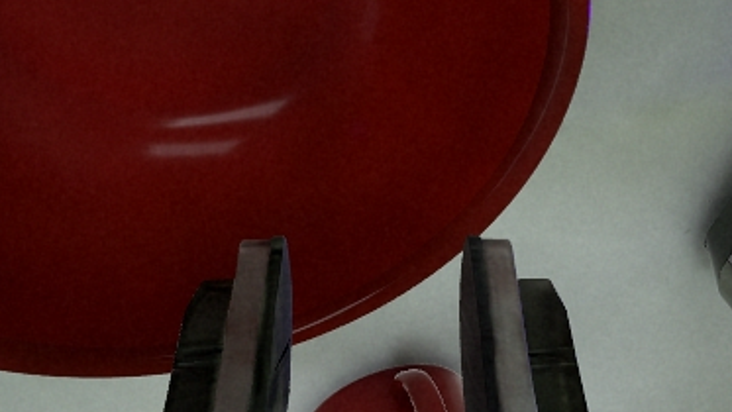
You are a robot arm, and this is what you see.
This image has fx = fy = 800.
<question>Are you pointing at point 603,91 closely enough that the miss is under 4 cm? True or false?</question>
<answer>False.</answer>
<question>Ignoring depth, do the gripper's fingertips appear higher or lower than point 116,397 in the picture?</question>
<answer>Higher.</answer>
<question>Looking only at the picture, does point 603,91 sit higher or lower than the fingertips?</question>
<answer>Higher.</answer>
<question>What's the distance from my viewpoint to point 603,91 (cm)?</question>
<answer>27.6</answer>
